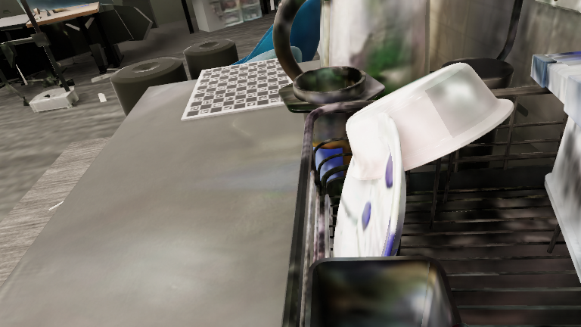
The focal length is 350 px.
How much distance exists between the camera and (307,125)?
0.303 metres

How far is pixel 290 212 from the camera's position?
0.396 metres

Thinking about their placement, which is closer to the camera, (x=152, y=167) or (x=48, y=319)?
(x=48, y=319)

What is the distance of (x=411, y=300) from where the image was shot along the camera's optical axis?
159mm

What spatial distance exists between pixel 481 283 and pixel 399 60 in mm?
267

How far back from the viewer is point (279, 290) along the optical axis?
31.2cm

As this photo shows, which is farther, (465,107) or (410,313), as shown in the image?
(465,107)

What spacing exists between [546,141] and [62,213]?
0.551m

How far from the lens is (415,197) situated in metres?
0.362

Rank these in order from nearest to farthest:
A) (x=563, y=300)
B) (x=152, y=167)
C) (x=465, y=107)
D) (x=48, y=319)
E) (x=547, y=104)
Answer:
(x=465, y=107) < (x=563, y=300) < (x=48, y=319) < (x=547, y=104) < (x=152, y=167)

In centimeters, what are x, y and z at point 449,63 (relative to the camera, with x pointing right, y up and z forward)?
(16.8, 10.6, 37.1)

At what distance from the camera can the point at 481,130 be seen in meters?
0.213

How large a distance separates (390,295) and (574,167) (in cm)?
13.5

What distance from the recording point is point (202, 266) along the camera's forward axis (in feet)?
1.141

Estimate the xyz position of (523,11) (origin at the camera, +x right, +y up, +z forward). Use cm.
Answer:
(27.7, 18.0, 41.9)

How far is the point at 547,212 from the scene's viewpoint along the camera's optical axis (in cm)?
32.1

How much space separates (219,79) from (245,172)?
15.35 inches
